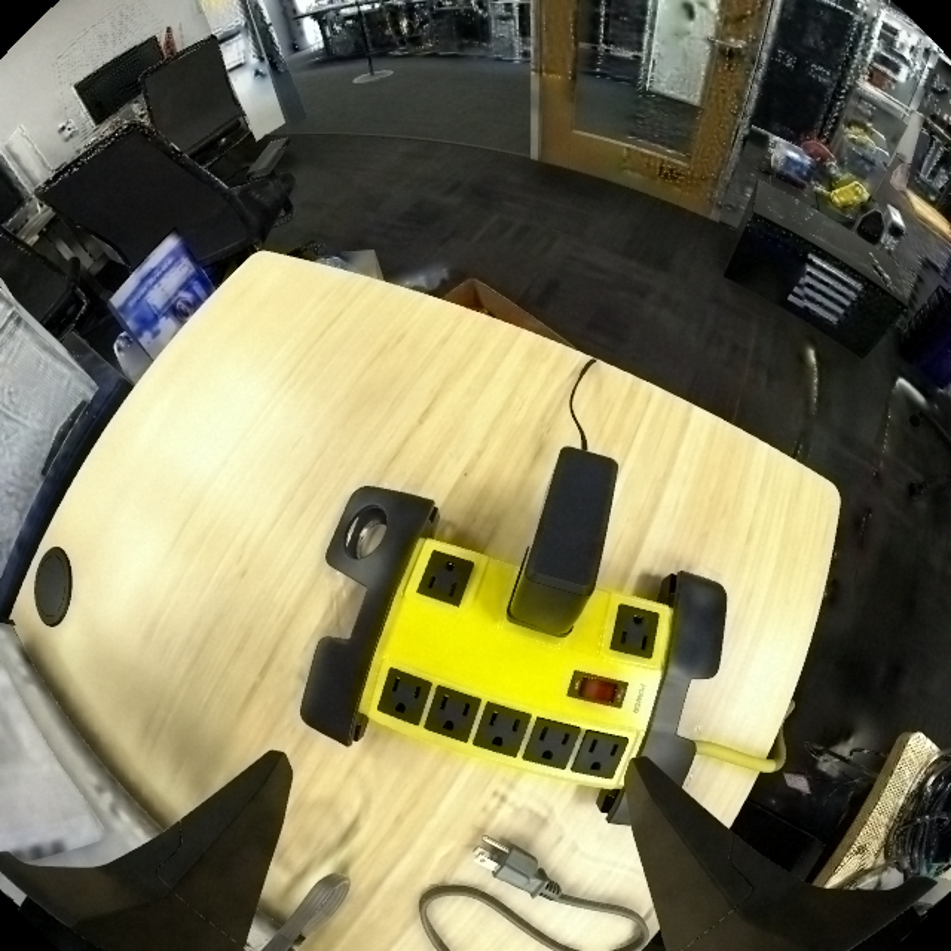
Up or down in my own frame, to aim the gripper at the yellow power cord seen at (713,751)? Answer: The gripper should go down.
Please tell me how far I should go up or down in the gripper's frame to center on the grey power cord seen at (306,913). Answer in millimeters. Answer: Move the gripper 178 mm down.
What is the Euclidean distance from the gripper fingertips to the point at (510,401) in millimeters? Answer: The point at (510,401) is 279 mm away.
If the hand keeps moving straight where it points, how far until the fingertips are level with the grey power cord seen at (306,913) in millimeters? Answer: About 9 mm, forward only.
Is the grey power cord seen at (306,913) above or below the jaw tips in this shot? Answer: In the shot, the grey power cord seen at (306,913) is below the jaw tips.
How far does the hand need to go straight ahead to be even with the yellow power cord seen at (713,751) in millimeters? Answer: Something like 89 mm.
